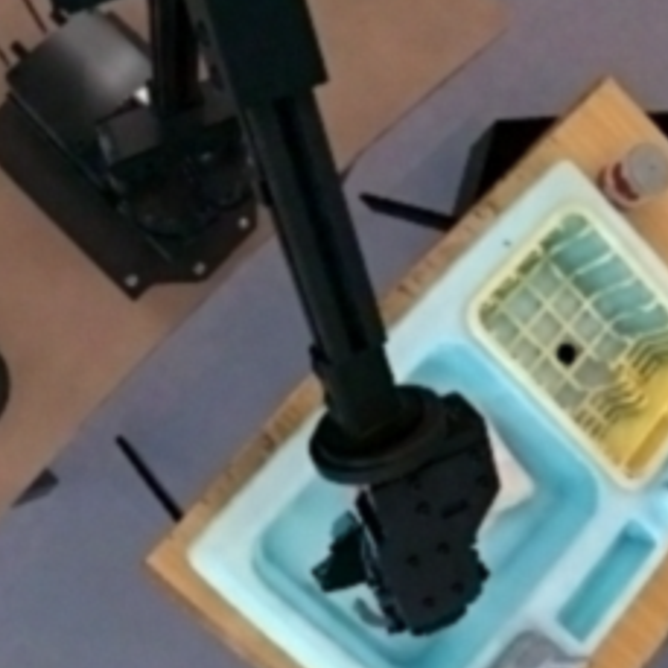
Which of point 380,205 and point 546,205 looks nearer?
point 546,205

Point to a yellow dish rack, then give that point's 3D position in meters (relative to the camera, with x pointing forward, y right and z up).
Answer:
(640, 447), at (0.502, 0.226, -0.084)

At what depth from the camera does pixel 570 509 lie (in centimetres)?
50.7

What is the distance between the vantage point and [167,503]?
1044 millimetres

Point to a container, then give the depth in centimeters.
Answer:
(637, 182), 54.7 centimeters

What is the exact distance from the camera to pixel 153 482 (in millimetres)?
1095

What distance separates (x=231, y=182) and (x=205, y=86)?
0.230ft

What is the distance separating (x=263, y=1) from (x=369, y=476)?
151mm

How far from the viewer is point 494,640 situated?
453 mm

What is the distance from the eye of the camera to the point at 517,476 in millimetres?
514

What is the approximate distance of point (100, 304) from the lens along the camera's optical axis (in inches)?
21.47

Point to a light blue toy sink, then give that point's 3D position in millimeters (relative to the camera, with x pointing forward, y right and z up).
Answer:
(523,660), at (433, 120, -215)

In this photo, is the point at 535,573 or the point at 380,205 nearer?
the point at 535,573

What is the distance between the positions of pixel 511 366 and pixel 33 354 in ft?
1.167

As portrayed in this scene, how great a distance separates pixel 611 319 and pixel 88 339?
1.340ft

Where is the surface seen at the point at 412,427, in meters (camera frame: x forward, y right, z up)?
(0.241, 0.026, -0.031)

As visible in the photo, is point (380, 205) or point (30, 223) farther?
point (380, 205)

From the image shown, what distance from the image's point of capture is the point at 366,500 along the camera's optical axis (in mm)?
284

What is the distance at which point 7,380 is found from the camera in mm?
518

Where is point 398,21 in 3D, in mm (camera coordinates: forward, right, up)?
(620, 53, 284)
